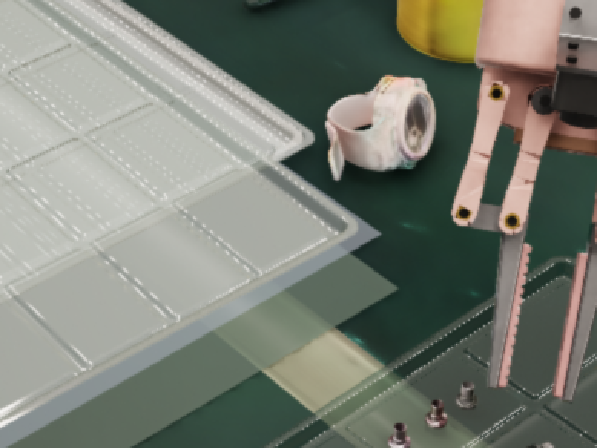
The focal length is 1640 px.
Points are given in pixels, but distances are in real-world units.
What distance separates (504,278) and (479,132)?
0.057 meters

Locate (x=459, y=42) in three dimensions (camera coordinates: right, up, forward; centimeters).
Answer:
(8.7, 9.8, 90.0)

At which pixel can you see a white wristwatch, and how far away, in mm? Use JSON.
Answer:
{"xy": [412, 123], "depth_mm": 821}

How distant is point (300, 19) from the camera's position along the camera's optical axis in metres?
0.945

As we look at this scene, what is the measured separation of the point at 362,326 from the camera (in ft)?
2.442

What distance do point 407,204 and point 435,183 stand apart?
0.023 meters

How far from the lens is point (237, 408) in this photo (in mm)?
704

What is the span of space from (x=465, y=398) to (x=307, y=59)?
27.9 cm

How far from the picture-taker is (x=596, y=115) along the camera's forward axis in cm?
59.9

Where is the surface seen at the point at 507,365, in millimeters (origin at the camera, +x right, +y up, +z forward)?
(81, -55, 640)

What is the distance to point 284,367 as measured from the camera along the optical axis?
2.374ft

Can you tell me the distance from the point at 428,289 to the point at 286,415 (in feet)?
0.343

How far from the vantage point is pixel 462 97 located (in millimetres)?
884

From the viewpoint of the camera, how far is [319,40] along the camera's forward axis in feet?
3.042

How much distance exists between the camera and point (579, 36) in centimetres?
62.3
